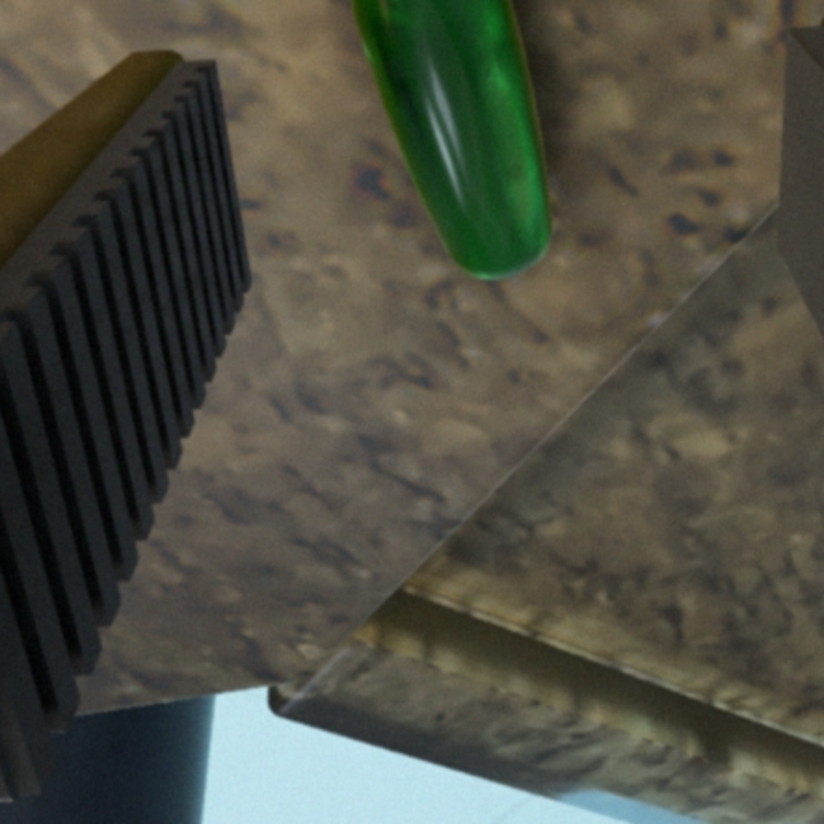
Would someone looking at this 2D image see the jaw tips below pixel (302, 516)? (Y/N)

N

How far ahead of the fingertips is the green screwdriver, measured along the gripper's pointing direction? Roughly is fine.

approximately 0.07 m

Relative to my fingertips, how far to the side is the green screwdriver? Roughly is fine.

0.01 m to the left

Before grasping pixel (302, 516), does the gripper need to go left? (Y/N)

Y

